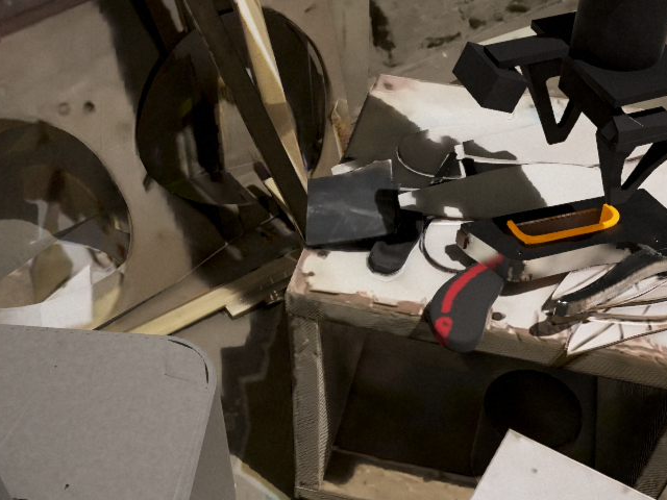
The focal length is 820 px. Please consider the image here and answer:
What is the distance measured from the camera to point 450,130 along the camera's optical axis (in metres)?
0.756

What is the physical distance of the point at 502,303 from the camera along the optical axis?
61.2 centimetres

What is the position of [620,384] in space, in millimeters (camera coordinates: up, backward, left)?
(-129, -781, -275)

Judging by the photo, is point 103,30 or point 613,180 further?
point 103,30

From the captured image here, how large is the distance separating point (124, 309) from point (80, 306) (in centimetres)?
6.1

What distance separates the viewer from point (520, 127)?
2.494ft

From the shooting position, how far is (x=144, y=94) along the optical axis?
0.925 metres

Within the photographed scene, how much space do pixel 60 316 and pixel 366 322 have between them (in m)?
0.467

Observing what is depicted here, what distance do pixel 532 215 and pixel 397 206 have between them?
104 mm

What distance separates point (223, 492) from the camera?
710 mm

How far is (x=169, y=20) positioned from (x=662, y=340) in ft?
2.056

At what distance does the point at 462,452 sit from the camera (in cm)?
84.4

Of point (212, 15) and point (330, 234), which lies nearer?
point (330, 234)

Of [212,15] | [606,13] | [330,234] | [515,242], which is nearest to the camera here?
[606,13]

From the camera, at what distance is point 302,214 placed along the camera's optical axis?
96.7 centimetres

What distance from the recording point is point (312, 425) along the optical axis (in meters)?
0.735

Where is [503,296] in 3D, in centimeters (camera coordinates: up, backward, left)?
(-3.5, -61.7, -12.9)
